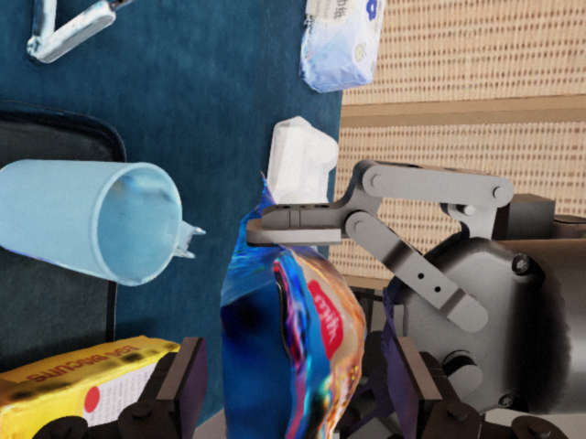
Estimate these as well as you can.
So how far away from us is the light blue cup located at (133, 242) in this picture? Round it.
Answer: 32 cm.
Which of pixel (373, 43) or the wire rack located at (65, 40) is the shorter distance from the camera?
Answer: The wire rack located at (65, 40).
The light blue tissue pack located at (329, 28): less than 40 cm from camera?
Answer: No.
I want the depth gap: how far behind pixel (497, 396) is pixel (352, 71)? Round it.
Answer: 48 cm.
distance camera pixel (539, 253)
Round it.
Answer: 18 cm.
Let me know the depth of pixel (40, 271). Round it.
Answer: 33 cm.
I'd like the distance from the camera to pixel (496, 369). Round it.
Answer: 19 cm.
